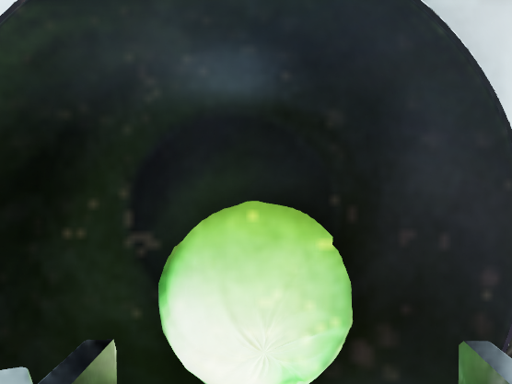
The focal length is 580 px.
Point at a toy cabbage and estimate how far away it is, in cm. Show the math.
Pixel: (290, 310)
Edges: (161, 322), (348, 276)
Apparent size = √((348 - 161)² + (322 - 276)²) = 193 px
Real size ≈ 5.7 cm
Depth = focal length · real size / apparent size = 580 · 5.7 / 193 = 17.1 cm
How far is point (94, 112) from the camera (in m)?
0.193
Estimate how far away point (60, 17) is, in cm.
15.5
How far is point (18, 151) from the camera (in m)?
0.178
